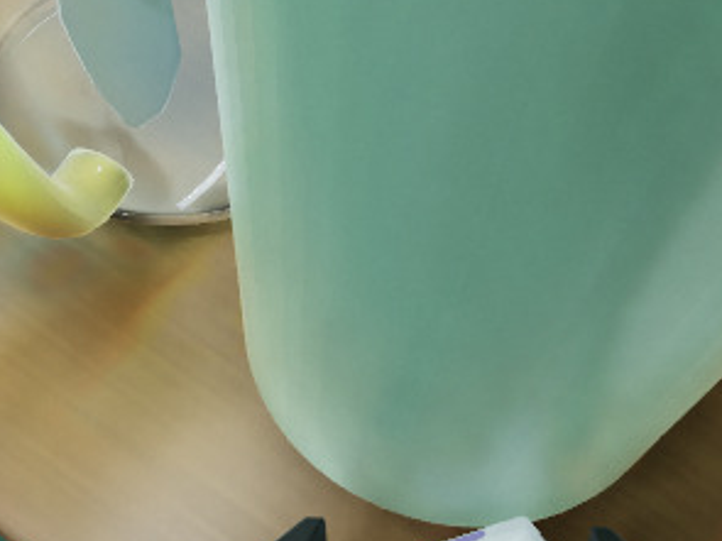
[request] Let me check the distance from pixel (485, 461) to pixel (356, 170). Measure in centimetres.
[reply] 4.8 cm
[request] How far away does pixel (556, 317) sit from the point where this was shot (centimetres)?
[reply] 7.0 cm
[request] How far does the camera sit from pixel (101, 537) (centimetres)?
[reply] 12.4 cm
